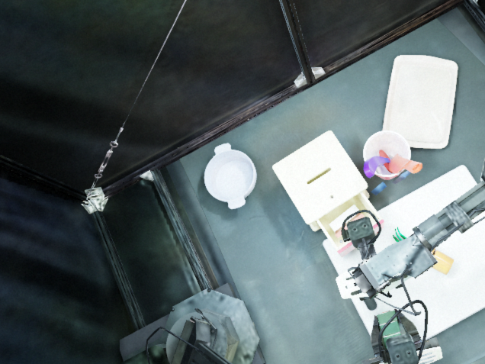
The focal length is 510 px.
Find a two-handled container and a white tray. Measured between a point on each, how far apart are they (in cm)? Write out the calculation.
Two-handled container: at (223, 175), depth ≈ 121.3 cm
White tray: at (419, 111), depth ≈ 119.0 cm
Difference across the image ≈ 48.5 cm
Depth difference = 121.3 - 119.0 = 2.3 cm
Straight-line distance = sqrt(difference across the image^2 + depth difference^2) = sqrt(48.5^2 + 2.3^2) = 48.6 cm
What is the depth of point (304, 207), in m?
1.053
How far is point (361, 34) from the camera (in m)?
1.201
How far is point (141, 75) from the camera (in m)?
0.932
